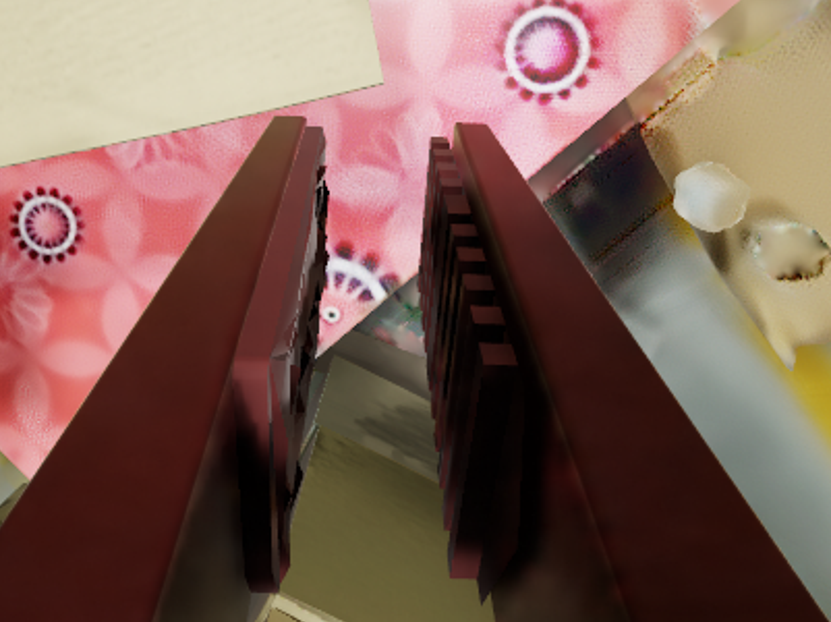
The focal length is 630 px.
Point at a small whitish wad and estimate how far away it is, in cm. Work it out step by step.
Pixel: (713, 185)
Edges: (680, 172), (739, 220)
Span in pixels = sqrt((739 - 680)^2 + (220 - 172)^2) = 76 px
Real span ≈ 5.3 cm
Depth = focal length * real span / span in pixels = 630 * 5.3 / 76 = 43.9 cm
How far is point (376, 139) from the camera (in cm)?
40.8
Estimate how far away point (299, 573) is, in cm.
50.6
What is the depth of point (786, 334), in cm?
50.3
